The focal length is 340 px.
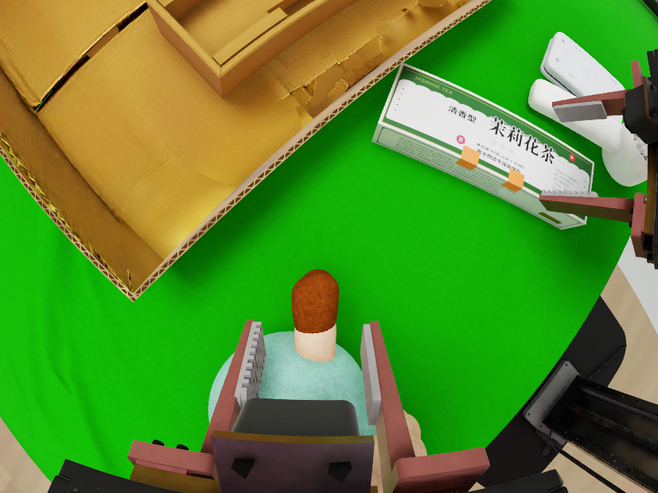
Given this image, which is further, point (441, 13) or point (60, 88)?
point (441, 13)

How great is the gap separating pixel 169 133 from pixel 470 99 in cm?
22.7

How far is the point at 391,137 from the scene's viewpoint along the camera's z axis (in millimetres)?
235

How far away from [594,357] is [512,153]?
78.9cm

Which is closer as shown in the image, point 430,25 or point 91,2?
point 91,2

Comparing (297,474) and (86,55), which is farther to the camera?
(86,55)

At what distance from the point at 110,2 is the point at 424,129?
0.272m

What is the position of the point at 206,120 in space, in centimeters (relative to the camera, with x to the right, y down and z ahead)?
(-9.0, -9.3, 22.9)

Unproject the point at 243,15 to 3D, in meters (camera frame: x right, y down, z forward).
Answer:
(-0.060, -0.161, 0.196)

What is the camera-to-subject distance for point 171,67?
0.701 ft

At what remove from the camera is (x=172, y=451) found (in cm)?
7.7

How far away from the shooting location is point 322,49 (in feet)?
0.795

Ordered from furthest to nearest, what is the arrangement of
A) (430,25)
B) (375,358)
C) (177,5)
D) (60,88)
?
(430,25) → (60,88) → (177,5) → (375,358)

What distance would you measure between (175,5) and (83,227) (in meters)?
0.153

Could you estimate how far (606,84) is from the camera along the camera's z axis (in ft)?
0.816

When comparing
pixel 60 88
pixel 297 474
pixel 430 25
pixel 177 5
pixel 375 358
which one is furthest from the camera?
pixel 430 25

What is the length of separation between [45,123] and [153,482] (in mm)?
272

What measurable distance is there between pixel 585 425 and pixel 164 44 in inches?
36.31

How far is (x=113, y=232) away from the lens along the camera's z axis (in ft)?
0.654

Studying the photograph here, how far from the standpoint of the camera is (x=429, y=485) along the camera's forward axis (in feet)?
0.255

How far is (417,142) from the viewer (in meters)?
0.227

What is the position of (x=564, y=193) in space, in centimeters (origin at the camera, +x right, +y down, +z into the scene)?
(15.2, -3.3, 18.2)

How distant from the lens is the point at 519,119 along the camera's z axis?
22.5cm
